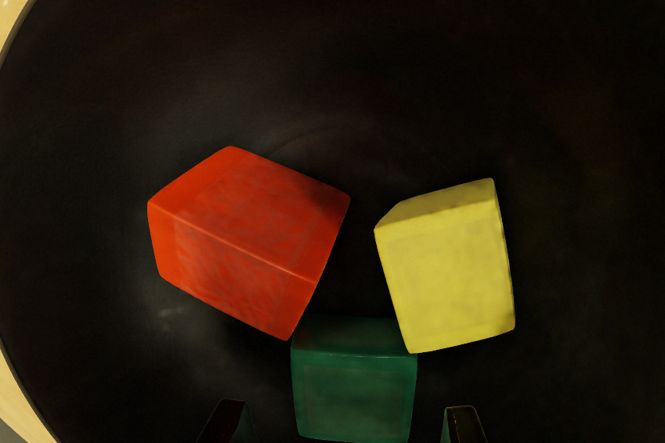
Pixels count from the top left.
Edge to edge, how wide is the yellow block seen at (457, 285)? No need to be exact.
1 inch
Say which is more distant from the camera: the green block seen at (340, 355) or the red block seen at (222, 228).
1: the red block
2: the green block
2
